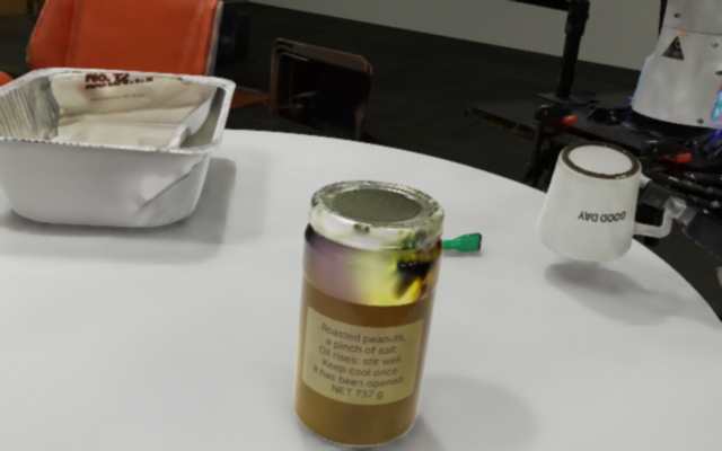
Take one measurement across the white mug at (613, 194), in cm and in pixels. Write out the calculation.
True size: about 11.3 cm
Edge pixels: (592, 262), (627, 151)
Size in pixels = sqrt((627 - 592)^2 + (262 - 151)^2) = 116 px
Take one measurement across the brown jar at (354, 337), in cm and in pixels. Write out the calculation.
True size: about 8.5 cm
Edge pixels: (297, 331), (428, 345)
Size in pixels = sqrt((428 - 297)^2 + (345 - 331)^2) = 132 px
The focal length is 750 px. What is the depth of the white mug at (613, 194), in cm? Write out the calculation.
Depth = focal length * true size / size in pixels = 750 * 11.3 / 116 = 73.1 cm
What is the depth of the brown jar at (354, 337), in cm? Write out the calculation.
Depth = focal length * true size / size in pixels = 750 * 8.5 / 132 = 48.3 cm
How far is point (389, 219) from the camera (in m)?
0.449
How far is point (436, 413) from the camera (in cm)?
53.5
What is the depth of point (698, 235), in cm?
69.3
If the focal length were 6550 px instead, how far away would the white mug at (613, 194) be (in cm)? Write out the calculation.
Depth = focal length * true size / size in pixels = 6550 * 11.3 / 116 = 638.1 cm
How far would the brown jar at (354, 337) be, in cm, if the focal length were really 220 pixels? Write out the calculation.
Depth = focal length * true size / size in pixels = 220 * 8.5 / 132 = 14.2 cm
